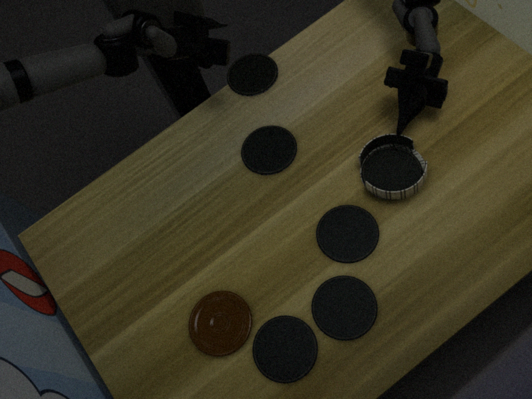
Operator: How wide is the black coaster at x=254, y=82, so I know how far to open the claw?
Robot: Around 4.2 inches, I'd say.
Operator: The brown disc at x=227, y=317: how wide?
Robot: It's about 4.2 inches across.
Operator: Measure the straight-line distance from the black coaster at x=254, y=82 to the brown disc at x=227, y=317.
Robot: approx 18.6 inches
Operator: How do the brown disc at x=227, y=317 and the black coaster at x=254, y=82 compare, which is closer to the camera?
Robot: Should be the brown disc.
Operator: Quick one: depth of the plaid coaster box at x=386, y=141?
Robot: Approximately 36.2 inches.
